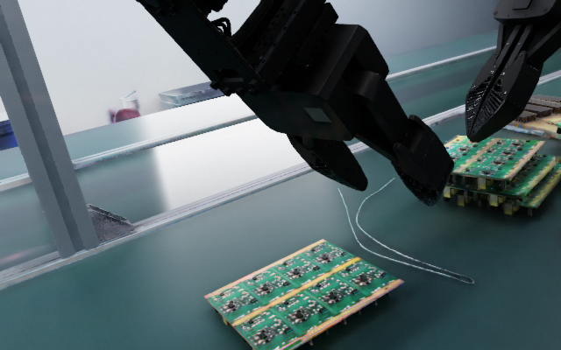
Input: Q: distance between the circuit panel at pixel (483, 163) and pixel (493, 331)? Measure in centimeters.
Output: My estimate is 20.8 cm.
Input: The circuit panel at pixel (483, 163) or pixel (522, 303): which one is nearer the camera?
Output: Pixel (522, 303), it seems.
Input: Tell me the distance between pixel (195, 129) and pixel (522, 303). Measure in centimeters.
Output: Estimated: 75.8 cm.
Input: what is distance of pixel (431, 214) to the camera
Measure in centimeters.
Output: I'd say 45.6 cm.
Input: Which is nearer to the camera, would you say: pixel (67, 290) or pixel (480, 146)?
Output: Pretty sure it's pixel (67, 290).
